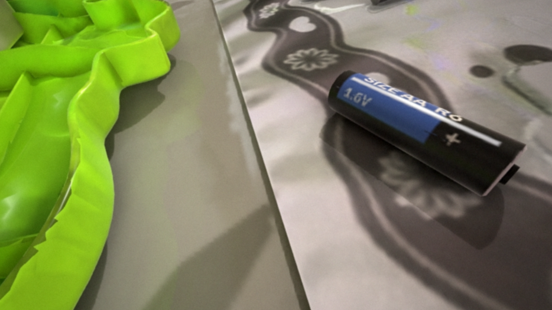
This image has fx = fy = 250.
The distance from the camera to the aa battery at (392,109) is 6.5 cm.
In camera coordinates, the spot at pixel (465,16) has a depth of 12.2 cm.
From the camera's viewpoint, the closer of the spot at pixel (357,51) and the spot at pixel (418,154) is the spot at pixel (418,154).
